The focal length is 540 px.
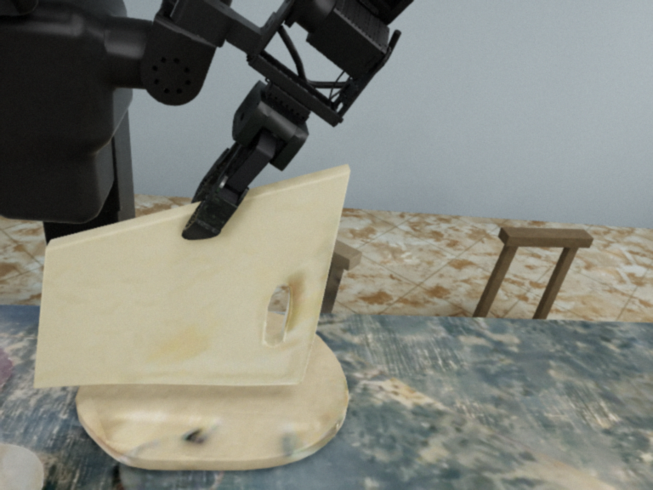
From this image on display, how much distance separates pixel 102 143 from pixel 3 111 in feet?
0.440

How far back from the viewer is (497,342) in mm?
921

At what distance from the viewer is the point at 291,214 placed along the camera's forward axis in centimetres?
56.7

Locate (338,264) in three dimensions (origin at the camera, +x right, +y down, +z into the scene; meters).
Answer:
(0.039, 0.063, 1.695)

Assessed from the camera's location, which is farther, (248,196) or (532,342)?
(532,342)

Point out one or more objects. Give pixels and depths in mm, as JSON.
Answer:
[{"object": "pale board", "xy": [135, 292], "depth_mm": 594}]

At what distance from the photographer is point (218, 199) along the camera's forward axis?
51.3cm

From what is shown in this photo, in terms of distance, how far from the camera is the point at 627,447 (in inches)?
29.84

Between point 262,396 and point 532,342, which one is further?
point 532,342

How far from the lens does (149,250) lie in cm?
56.8

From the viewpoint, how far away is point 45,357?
0.628m

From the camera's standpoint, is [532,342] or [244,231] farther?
[532,342]

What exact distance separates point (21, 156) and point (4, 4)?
0.254 meters

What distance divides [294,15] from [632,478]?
2.338 ft

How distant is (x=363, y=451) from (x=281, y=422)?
0.114 meters

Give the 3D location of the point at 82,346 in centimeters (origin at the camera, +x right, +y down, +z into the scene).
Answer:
(-28.5, 11.8, 62.6)

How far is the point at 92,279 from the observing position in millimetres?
578

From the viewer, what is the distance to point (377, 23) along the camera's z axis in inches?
19.09
